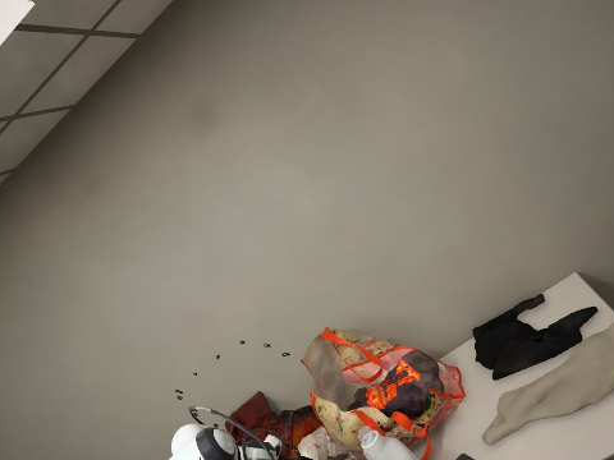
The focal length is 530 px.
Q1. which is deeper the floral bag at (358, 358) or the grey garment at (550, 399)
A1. floral bag

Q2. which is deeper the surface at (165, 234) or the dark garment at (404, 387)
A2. surface at (165, 234)

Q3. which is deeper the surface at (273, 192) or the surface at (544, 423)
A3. surface at (273, 192)

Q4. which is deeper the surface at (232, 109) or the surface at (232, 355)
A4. surface at (232, 355)

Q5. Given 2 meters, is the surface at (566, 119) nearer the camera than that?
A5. yes

